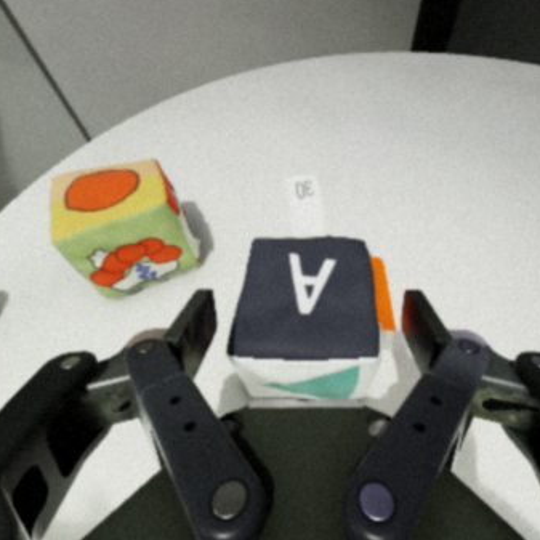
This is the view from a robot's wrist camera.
Estimate how far from the lens the square plush toy located at (338, 290) is. Use centimetres. Round it. Tell me briefly. Maybe 17 centimeters.
on the wrist cam picture how far up or down is the spot at (101, 236) from where the fingers aim
Use centimetres. Round it. Tell me briefly. Jog 1 centimeter up.
how to center the jaws on the spot at (412, 149)? left or right, up or down, how much
Use centimetres. Round it. Tell me briefly. Shift it 13 centimeters to the right and 5 centimeters up.
right shift needed to reach the square plush toy located at (338, 290)? yep
The spot at (101, 236): how far in front of the fingers, along the direction the hand points? Use centimetres. Round it. Tell me briefly. 6 centimeters along the approach axis.
how far do I still have to push forward to be even with the spot at (412, 149)
Use centimetres. Round it. Tell me briefly. Still 27 centimeters.
Estimate the left/right move needed to align the gripper with the spot at (101, 236). Use centimetres. Round it. Tell me briefly. I'd say 14 centimeters to the left.
